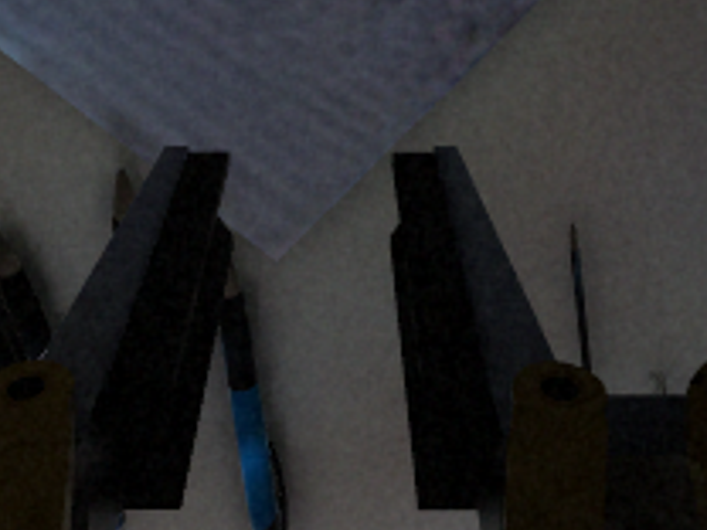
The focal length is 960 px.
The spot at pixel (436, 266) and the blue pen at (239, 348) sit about 0.205 meters from each other.
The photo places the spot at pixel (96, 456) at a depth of 0.113 meters.
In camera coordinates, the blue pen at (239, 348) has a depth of 0.336 meters.
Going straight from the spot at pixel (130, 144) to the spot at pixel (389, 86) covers 0.085 meters.
